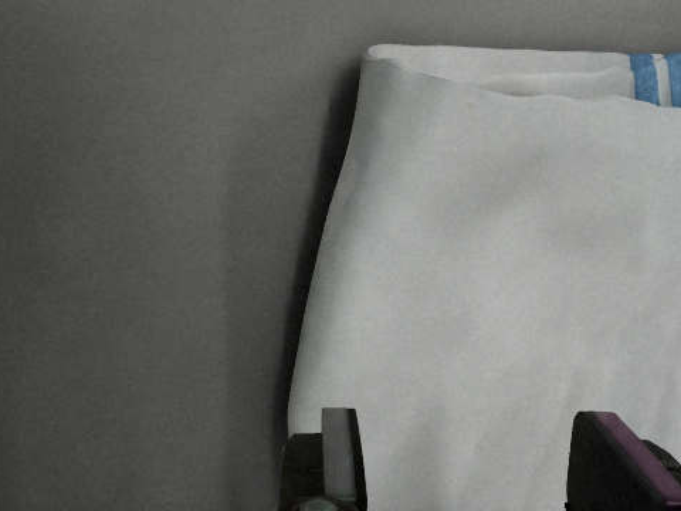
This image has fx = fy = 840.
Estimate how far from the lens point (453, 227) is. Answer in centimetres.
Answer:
21 centimetres
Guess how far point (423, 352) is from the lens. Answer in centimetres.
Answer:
22 centimetres
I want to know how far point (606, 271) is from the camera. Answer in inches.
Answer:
10 inches
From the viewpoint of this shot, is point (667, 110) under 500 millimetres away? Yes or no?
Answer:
yes
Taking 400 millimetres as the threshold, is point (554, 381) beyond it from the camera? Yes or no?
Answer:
no
